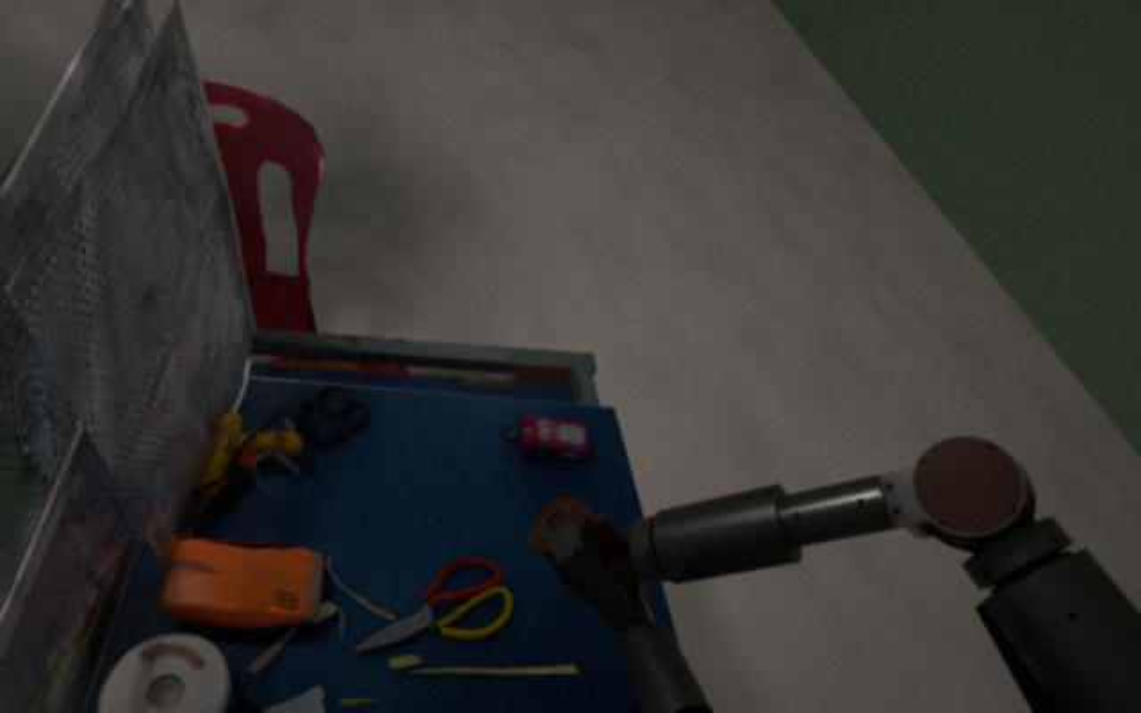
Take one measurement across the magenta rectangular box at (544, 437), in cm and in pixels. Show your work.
True size ≈ 13.0 cm
Edge pixels: (506, 434), (590, 441)
Size in the image = √((590 - 506)² + (441 - 434)²) = 84 px
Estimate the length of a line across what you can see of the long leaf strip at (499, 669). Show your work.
True size ≈ 19.2 cm
Edge pixels: (420, 669), (575, 669)
Size in the image = 575 - 420 = 155 px
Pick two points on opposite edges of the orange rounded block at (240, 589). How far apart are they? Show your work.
True size ≈ 9.7 cm
Edge pixels: (239, 629), (243, 542)
Size in the image = √((243 - 239)² + (629 - 542)²) = 87 px
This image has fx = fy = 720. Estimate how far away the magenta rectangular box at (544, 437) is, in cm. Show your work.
Depth = focal length · true size / size in the image = 720 · 13.0 / 84 = 111.4 cm
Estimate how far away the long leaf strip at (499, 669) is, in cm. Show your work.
Depth = focal length · true size / size in the image = 720 · 19.2 / 155 = 89.2 cm
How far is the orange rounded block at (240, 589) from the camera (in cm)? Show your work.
Depth = focal length · true size / size in the image = 720 · 9.7 / 87 = 80.3 cm
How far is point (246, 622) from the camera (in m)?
0.820
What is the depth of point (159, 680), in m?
0.740
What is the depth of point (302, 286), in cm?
176.0
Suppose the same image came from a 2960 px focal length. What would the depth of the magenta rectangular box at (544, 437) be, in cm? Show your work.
Depth = focal length · true size / size in the image = 2960 · 13.0 / 84 = 458.1 cm
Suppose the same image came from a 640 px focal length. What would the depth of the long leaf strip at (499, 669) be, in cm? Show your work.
Depth = focal length · true size / size in the image = 640 · 19.2 / 155 = 79.3 cm
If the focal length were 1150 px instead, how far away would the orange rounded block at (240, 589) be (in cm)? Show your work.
Depth = focal length · true size / size in the image = 1150 · 9.7 / 87 = 128.2 cm
